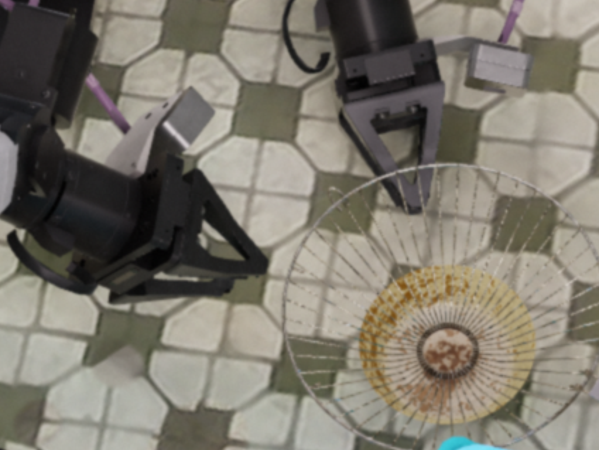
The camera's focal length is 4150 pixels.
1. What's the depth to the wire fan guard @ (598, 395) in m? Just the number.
2.62
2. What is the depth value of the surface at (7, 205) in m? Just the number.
2.47
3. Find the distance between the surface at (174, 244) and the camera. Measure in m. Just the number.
2.57
